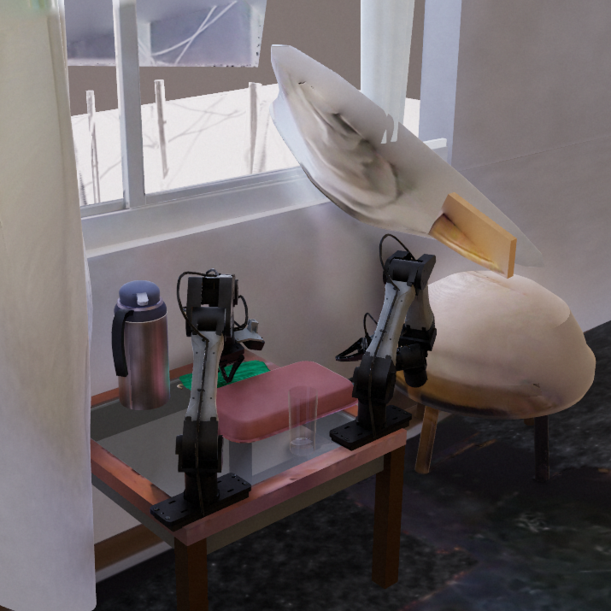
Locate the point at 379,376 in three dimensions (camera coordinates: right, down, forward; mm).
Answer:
(160, 153, 2189)

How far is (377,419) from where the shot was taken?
2208mm

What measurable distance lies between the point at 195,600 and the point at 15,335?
24.25 inches

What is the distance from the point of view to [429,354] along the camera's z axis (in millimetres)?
2708

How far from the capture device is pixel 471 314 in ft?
8.86

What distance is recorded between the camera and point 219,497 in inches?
76.93

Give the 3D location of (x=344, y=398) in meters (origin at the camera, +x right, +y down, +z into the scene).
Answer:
(0.092, 0.217, 2.365)

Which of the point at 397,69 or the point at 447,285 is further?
the point at 447,285

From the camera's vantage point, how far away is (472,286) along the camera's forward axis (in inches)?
110.46

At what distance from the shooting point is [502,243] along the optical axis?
2671mm

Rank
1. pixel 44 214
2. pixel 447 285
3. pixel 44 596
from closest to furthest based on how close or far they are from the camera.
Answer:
pixel 44 214 → pixel 44 596 → pixel 447 285

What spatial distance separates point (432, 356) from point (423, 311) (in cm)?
28.7

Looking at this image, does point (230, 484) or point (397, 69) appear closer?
point (230, 484)

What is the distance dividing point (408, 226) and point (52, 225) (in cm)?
120.5

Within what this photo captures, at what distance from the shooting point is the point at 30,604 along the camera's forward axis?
7.093 ft

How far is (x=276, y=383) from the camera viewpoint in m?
2.39

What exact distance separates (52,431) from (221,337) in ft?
1.25

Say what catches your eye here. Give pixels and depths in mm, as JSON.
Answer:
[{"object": "clear drinking glass", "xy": [299, 414], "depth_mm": 2112}, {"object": "steel flask", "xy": [151, 345], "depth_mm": 2282}, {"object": "round chair", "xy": [521, 338], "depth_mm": 2654}]
